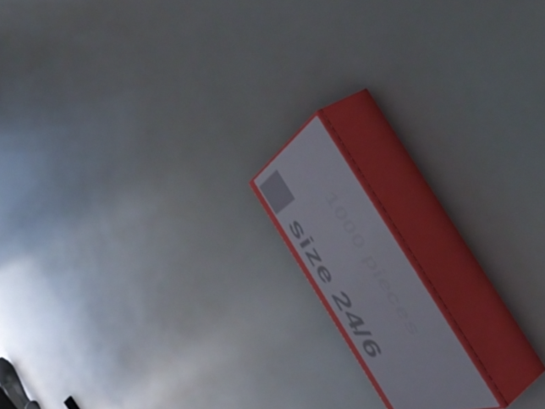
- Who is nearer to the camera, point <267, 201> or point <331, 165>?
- point <331, 165>
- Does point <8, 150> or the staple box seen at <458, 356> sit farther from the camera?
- point <8, 150>
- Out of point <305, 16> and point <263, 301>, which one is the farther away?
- point <263, 301>
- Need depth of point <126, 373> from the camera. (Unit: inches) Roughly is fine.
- about 16 inches
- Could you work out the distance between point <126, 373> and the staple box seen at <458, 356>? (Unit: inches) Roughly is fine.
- about 12 inches
